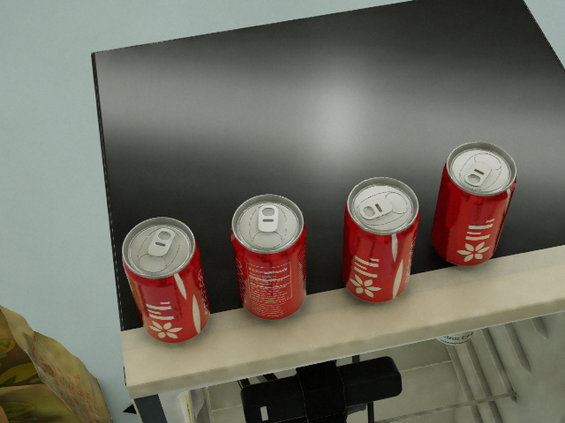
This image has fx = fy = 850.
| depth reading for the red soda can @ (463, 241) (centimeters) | 67.7 |
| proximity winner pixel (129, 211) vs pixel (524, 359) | pixel (129, 211) |
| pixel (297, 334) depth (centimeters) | 67.7 |
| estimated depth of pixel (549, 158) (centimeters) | 78.1 |
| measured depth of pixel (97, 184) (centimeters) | 183.0 |
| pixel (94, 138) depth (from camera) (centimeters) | 191.2 |
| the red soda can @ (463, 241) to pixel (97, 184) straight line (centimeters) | 127.9 |
